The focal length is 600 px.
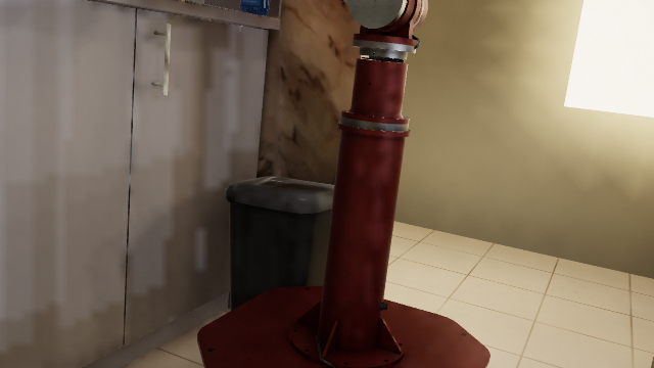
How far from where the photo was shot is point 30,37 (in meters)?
1.07

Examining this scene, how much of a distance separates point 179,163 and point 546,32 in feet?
6.60

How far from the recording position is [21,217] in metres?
1.12

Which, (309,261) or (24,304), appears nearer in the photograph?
(24,304)

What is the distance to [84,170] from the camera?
1.23m

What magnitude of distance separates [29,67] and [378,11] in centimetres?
63.7

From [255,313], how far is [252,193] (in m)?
0.31

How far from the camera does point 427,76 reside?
3.07m

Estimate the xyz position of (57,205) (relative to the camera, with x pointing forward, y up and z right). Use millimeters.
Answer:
(1190, -44, -536)

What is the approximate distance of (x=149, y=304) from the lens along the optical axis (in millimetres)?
1501

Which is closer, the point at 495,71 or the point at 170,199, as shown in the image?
the point at 170,199

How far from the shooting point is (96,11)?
1187 mm

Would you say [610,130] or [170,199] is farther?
[610,130]

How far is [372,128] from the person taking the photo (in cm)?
112.4

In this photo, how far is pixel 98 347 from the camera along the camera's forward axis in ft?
4.48

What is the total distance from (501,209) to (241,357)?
2.12 m

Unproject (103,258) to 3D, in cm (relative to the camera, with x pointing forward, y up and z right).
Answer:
(132.9, -16.5, -49.7)
